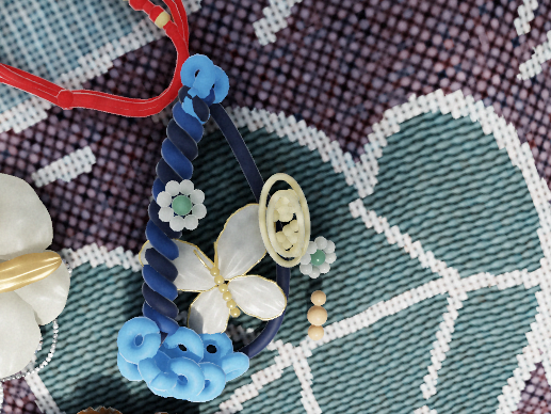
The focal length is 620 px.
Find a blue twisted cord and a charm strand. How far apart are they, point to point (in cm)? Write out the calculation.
Blue twisted cord: at (175, 377), depth ≈ 16.1 cm
Charm strand: at (287, 204), depth ≈ 15.8 cm
Offset in the image plane ≈ 5.3 cm
Depth offset = 16.1 - 15.8 = 0.3 cm
Straight-line distance = √(offset in the image plane² + depth offset²) = √(5.3² + 0.3²) = 5.3 cm
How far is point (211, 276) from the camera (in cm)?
17.1
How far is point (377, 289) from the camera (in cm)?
18.1
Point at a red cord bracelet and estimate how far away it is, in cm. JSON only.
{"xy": [27, 83], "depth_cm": 16.2}
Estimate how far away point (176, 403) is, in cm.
18.7
